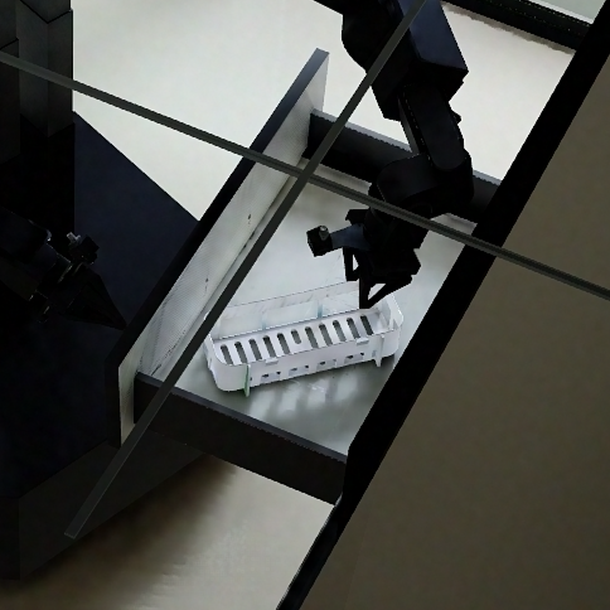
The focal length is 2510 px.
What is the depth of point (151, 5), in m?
4.642
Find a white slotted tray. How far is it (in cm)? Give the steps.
Location: (211, 347)
Edge pixels: (206, 358), (401, 314)
Size in the image = sqrt((401 - 206)^2 + (358 - 314)^2) = 200 px
Actual size ≈ 26.5 cm
Distance = focal length * actual size / size in the image = 2510 * 26.5 / 200 = 332.6 cm
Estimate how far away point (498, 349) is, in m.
1.400
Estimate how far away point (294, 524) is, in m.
3.877
